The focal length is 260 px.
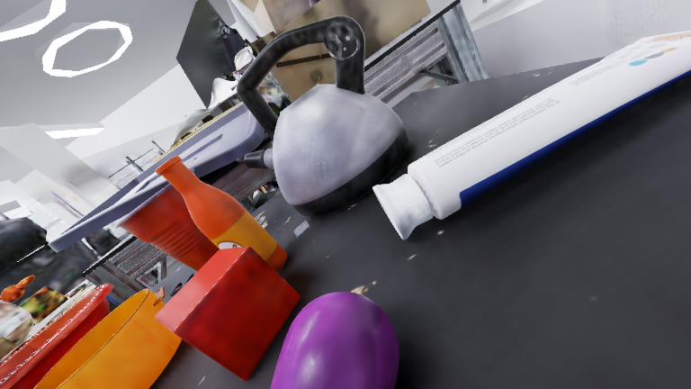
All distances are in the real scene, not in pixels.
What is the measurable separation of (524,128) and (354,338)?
0.378 feet

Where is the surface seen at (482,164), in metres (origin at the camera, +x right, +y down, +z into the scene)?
(0.063, -0.014, 0.120)

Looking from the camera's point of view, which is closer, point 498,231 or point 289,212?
point 498,231

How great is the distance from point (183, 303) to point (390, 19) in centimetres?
72.6

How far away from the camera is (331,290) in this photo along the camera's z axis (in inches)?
5.90

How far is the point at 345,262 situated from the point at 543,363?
107 millimetres

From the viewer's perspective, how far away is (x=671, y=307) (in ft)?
0.217

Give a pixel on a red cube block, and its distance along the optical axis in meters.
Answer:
(219,296), 0.128 meters

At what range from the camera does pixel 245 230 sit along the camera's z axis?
7.43 inches

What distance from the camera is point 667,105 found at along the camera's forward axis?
0.115 metres

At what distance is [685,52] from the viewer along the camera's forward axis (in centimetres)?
11.3

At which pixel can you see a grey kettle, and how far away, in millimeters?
(341, 140), 205 millimeters

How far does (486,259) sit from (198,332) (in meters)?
0.130

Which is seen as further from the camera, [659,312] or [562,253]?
[562,253]

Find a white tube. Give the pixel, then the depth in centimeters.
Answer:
(532, 133), 11.8 centimeters

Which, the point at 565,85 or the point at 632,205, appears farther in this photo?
the point at 565,85

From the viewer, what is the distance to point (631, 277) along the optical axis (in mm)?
75

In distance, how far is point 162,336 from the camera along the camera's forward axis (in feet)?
0.633

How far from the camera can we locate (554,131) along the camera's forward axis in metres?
0.117

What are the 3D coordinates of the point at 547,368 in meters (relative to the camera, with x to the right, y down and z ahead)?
(0.054, 0.047, 0.071)
